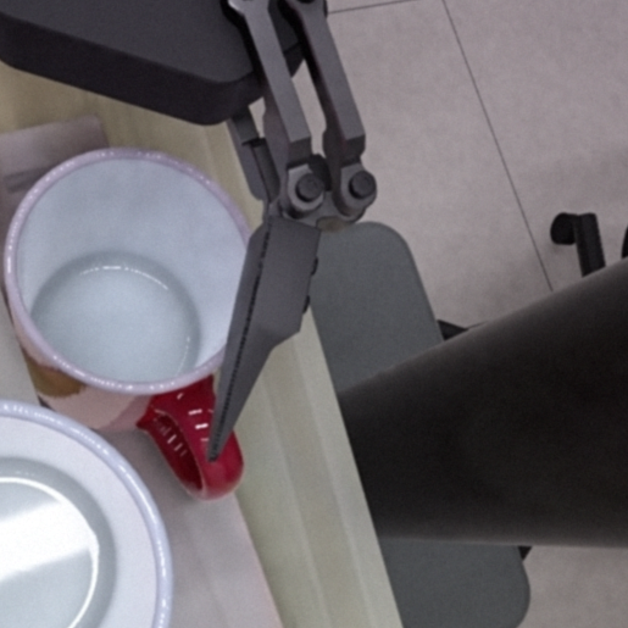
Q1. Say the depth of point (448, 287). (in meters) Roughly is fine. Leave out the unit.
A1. 1.3

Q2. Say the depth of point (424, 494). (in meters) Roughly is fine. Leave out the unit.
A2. 0.4

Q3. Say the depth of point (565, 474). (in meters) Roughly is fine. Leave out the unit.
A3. 0.3

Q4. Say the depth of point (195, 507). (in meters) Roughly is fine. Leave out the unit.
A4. 0.3

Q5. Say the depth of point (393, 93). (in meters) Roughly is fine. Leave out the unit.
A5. 1.4

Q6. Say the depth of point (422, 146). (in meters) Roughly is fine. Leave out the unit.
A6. 1.4

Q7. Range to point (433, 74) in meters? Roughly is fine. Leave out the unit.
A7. 1.4

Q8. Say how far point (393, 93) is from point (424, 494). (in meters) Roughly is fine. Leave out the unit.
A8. 1.1

